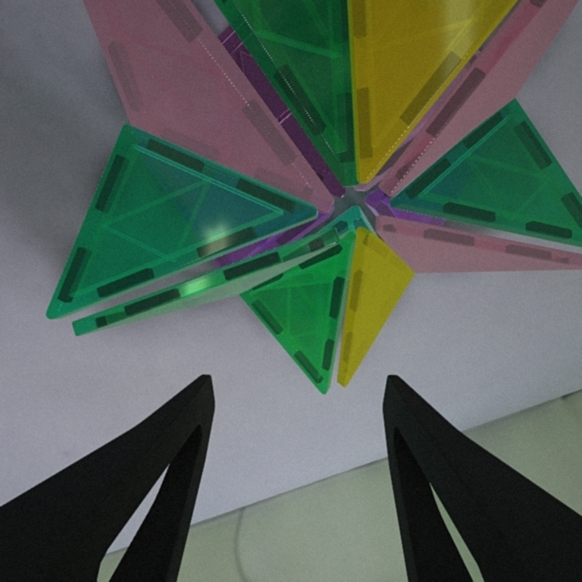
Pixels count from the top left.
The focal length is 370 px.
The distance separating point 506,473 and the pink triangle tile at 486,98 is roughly 10.7 cm.
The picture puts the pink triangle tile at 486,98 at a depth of 11.4 cm.
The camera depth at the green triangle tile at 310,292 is 14.4 cm.
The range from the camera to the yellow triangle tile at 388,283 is 16.2 cm.
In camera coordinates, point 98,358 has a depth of 19.2 cm.
